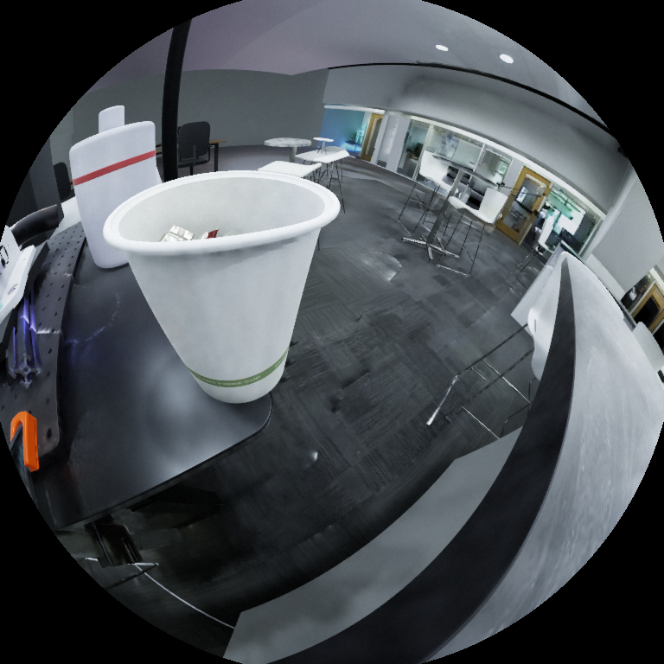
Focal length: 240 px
Relative to the camera, is point column 86, row 366 farther off than point column 553, row 303? no
Find the distance between the white paper cup located at column 200, row 228 and the camera. Tell me briefly. Close to 0.107 metres.
Point column 508, row 451 is how far from the camera? Answer in a sentence. That's 0.572 metres.
Point column 337, row 204 or point column 163, row 516: which one is farther away from the camera? Answer in a sentence. I think point column 163, row 516.
Point column 440, row 351 is how far from the camera? Answer in a sentence. It's 1.461 metres away.
Distance of point column 469, row 425 from the lens? Answer in a sentence. It's 1.119 metres away.
Please estimate how far point column 163, row 516 lies from the white paper cup located at column 200, row 228. Answer in a sentence. It's about 1.098 metres.
